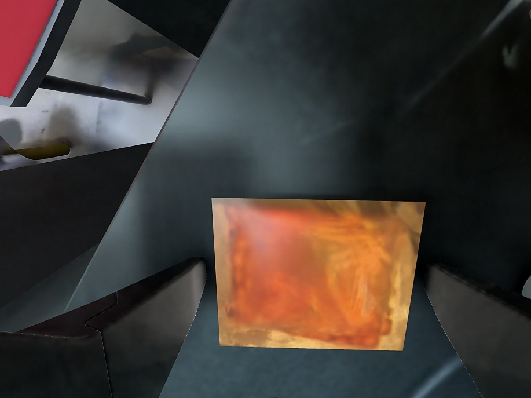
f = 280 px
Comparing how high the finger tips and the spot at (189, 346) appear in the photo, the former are higher.
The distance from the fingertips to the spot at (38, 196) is 15 inches.
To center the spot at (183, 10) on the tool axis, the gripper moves 3 inches left and 5 inches up.
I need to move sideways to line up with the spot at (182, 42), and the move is 4 inches left.
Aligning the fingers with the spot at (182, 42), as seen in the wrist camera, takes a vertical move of 4 inches up.
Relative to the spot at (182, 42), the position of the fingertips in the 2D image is lower.
